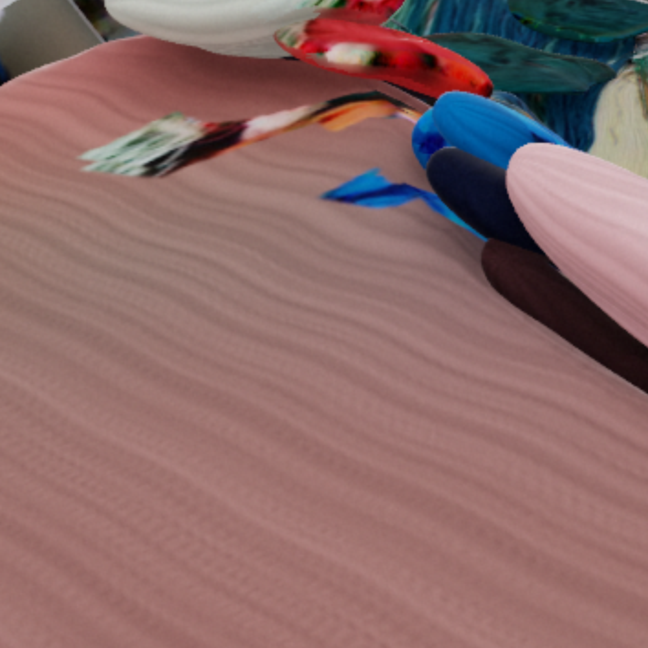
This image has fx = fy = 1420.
For this image, determine the depth of the spot at column 604, row 341.
a: 224.9 centimetres b: 65.6 centimetres c: 121.5 centimetres
=> b: 65.6 centimetres
how far between the bright blue yarn skein located at column 458, row 121 and the spot at column 583, row 127
a: 44.9 centimetres b: 23.1 centimetres c: 170.5 centimetres d: 87.5 centimetres
=> a: 44.9 centimetres
Determine whether the spot at column 625, row 59 is located at a distance greater than 200 centimetres from the camera.
a: Yes b: No
=> b: No
